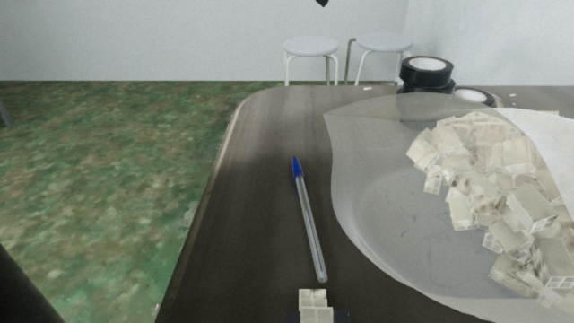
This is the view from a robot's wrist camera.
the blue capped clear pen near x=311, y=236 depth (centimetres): 26
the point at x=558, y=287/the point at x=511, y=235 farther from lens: point at x=511, y=235
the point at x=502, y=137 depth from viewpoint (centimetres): 28
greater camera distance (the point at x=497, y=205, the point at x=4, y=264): point at x=497, y=205
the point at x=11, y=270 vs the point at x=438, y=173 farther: point at x=438, y=173
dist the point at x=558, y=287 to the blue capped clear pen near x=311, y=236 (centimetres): 16
